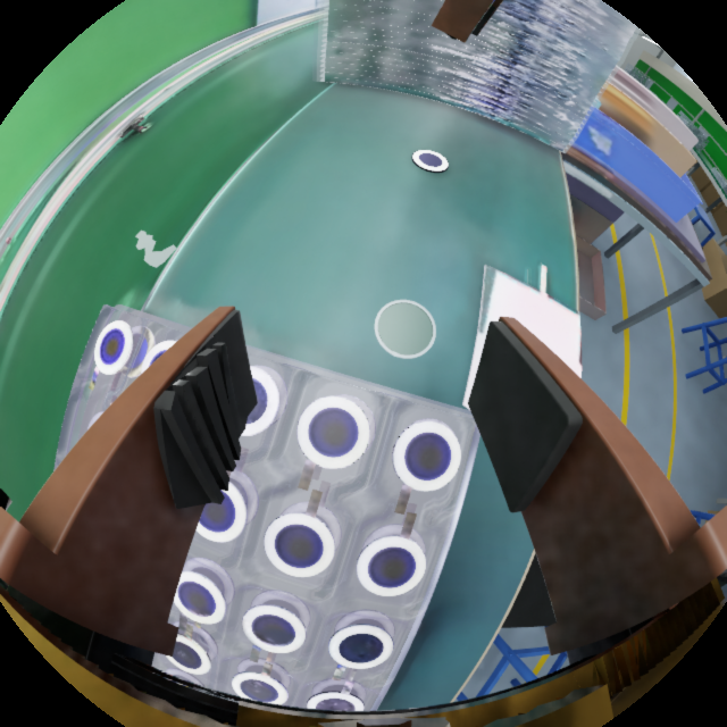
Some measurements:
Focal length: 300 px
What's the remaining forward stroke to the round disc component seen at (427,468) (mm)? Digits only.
47
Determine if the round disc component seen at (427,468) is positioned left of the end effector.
no
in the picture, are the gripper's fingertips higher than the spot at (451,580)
yes
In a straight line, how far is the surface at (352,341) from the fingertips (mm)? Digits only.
146
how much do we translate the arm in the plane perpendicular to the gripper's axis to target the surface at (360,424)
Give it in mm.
left: 2 and down: 81
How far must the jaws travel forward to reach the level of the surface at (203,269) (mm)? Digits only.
172
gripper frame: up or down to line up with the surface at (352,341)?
down
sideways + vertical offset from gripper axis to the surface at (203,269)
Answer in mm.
left: 137 and down: 12
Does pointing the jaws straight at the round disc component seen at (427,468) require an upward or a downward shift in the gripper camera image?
down
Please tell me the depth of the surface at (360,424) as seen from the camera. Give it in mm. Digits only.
169
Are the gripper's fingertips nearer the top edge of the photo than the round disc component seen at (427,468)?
yes
